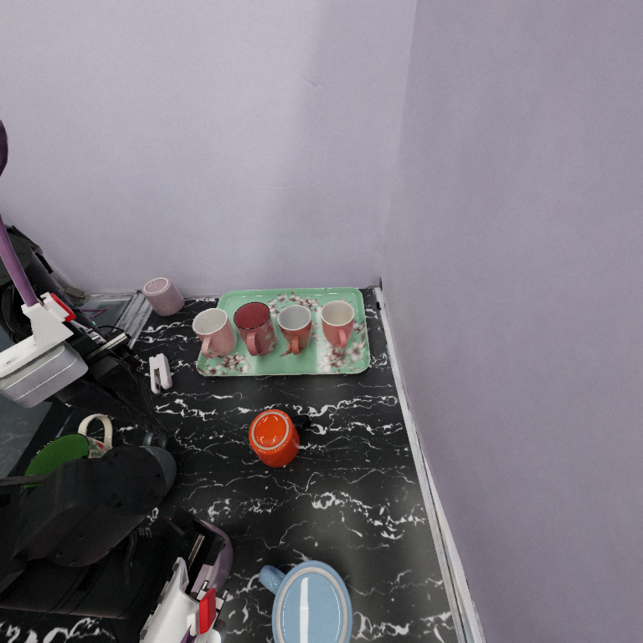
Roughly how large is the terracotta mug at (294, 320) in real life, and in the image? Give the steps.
Real span ≈ 11.9 cm
Edges: (290, 305), (304, 348)
Span in the image = √((304 − 290)² + (348 − 305)²) = 45 px
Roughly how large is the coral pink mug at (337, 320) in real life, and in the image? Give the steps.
Real span ≈ 11.7 cm
Edges: (337, 300), (337, 346)
Span in the image = 346 − 300 = 46 px
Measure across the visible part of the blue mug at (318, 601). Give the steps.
Real span ≈ 10.1 cm
Edges: (273, 601), (350, 601)
Span in the image = 350 − 273 = 77 px
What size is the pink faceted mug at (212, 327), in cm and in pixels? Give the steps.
Real span ≈ 12.4 cm
Edges: (206, 310), (223, 355)
Span in the image = √((223 − 206)² + (355 − 310)²) = 48 px
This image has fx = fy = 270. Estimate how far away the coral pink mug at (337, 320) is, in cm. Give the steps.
Depth = focal length × real span ÷ span in the image = 270 × 11.7 ÷ 46 = 68.7 cm
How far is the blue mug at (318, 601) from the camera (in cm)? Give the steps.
Depth = focal length × real span ÷ span in the image = 270 × 10.1 ÷ 77 = 35.4 cm
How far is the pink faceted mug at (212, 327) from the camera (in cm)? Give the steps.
Depth = focal length × real span ÷ span in the image = 270 × 12.4 ÷ 48 = 69.8 cm
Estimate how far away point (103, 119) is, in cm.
56.9
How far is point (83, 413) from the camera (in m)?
0.636
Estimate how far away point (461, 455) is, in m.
0.388
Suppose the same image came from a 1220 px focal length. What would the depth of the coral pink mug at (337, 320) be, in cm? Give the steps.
Depth = focal length × real span ÷ span in the image = 1220 × 11.7 ÷ 46 = 310.3 cm
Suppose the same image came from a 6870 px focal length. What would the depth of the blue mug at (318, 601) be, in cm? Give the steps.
Depth = focal length × real span ÷ span in the image = 6870 × 10.1 ÷ 77 = 901.1 cm
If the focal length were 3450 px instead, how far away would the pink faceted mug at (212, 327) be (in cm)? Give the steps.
Depth = focal length × real span ÷ span in the image = 3450 × 12.4 ÷ 48 = 891.2 cm
